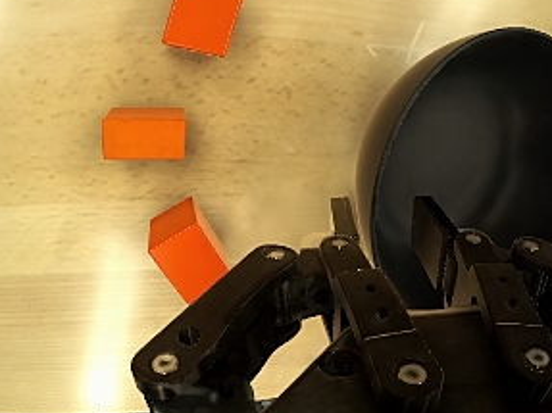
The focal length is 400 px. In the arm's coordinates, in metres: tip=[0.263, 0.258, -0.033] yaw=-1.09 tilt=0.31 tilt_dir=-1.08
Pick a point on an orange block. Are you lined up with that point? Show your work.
Orange block: at (164, 139)
Where the gripper would land: (373, 215)
Offset right in the image ≈ -0.082 m
Offset up in the image ≈ 0.031 m
Image right, in the arm's axes = (cos(yaw), sin(yaw)) = (cos(-1.09), sin(-1.09)) = (0.462, -0.887)
Image up, in the arm's axes = (-sin(yaw), cos(yaw)) = (0.887, 0.462)
Move = offset right · image right + offset up · image up = -0.082 · (0.462, -0.887) + 0.031 · (0.887, 0.462) = (-0.010, 0.087) m
Target = tip + move = (0.263, 0.258) + (-0.010, 0.087) = (0.253, 0.345) m
Length of the move = √((-0.010)² + 0.087²) = 0.088 m
Lined up (within 0.02 m)? 0.088 ≥ 0.02, so no
